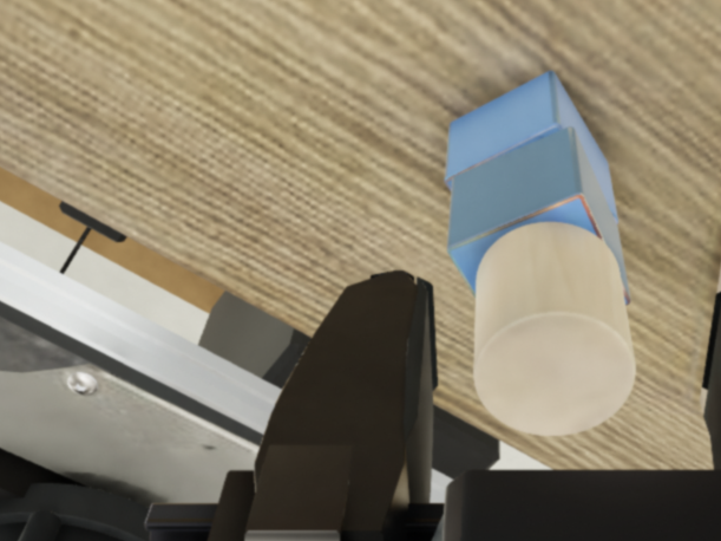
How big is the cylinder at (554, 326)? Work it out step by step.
Actual span ~ 4.1 cm
Edges: (554, 222), (554, 435)
Span in the image = 435 - 222 = 213 px
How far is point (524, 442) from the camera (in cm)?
31.6
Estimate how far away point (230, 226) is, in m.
0.270
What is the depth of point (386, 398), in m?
0.119
